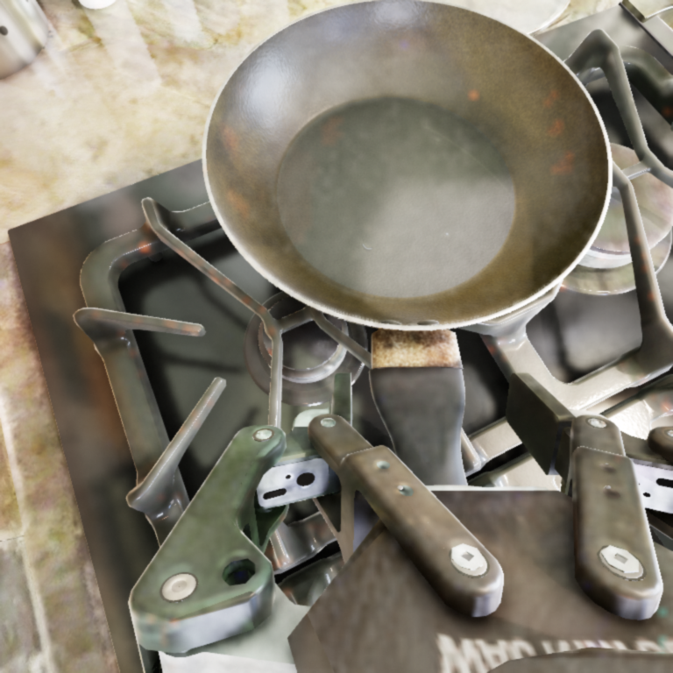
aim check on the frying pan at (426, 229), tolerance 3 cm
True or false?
false

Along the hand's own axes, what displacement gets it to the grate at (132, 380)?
The TCP reaches the grate at (132, 380) after a tool-frame translation of 16.0 cm left, 2.5 cm down and 5.6 cm forward.

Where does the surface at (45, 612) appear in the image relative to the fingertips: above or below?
The surface at (45, 612) appears below the fingertips in the image.

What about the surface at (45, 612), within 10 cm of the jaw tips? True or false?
false

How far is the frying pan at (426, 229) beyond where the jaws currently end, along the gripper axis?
Projected onto the approach axis, the distance from the fingertips to the frying pan at (426, 229) comes to 8.2 cm.

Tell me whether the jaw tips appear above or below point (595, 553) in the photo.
In the photo, the jaw tips are above point (595, 553).

